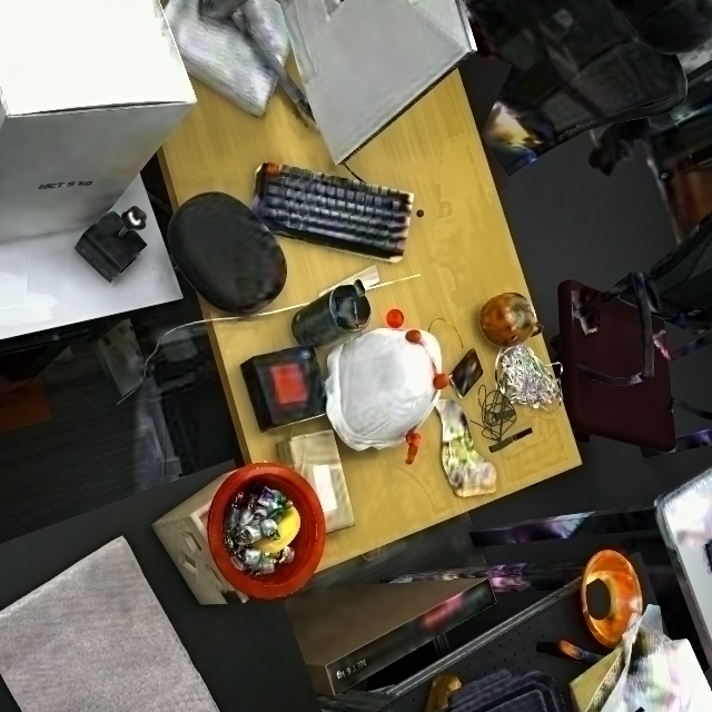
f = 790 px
**Please report the distance between the lens and the black keyboard located at column 328, row 216.
[A] 0.30 m [B] 1.43 m [C] 0.65 m**
[B]

**I want to know how far the grey rectangular panel located at column 354, row 45 is from the camera.
[A] 0.34 m [B] 1.22 m [C] 0.64 m**
[B]

**Which is the far one, point column 243, row 544 or point column 180, row 195?
[A] point column 180, row 195 [B] point column 243, row 544**
[A]

